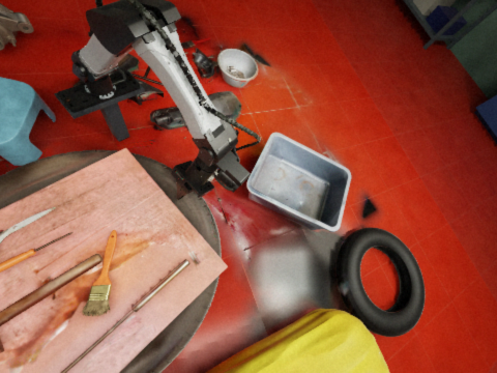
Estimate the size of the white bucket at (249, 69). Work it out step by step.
Actual size ~ 19.8 cm
Opposite edges: (220, 51), (249, 80)
Size in the image = sqrt((249 - 220)**2 + (80 - 51)**2) = 41 px
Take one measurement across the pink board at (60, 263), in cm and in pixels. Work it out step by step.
Actual size ~ 44.0 cm
Opposite edges: (10, 204), (138, 353)
Size in the image = sqrt((138 - 10)**2 + (353 - 204)**2) = 196 px
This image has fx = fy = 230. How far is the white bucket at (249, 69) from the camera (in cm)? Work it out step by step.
Distance = focal length * actual size / size in the image = 230 * 19.8 / 41 = 111.1 cm
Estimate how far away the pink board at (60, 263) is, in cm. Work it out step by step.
Distance = focal length * actual size / size in the image = 230 * 44.0 / 196 = 51.6 cm
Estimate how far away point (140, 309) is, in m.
0.52
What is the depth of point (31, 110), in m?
0.70
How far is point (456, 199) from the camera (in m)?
1.40
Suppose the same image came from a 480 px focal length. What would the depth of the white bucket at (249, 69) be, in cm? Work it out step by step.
Distance = focal length * actual size / size in the image = 480 * 19.8 / 41 = 231.8 cm
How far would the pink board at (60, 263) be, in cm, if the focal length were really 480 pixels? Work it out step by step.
Distance = focal length * actual size / size in the image = 480 * 44.0 / 196 = 107.8 cm
